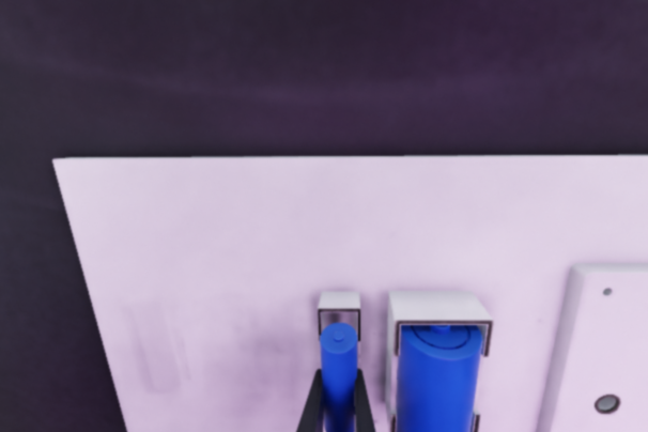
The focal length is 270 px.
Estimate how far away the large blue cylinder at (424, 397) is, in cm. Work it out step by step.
Real size ≈ 3.1 cm
Edges: (396, 396), (474, 400)
Size in pixels = sqrt((474 - 396)^2 + (400 - 396)^2) = 78 px
Depth = focal length * real size / size in pixels = 270 * 3.1 / 78 = 10.7 cm
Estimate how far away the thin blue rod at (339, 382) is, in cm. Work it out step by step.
Real size ≈ 1.2 cm
Edges: (322, 382), (354, 382)
Size in pixels = 354 - 322 = 32 px
Depth = focal length * real size / size in pixels = 270 * 1.2 / 32 = 10.1 cm
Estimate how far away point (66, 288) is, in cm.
13.5
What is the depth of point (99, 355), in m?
0.145
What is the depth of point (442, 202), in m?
0.115
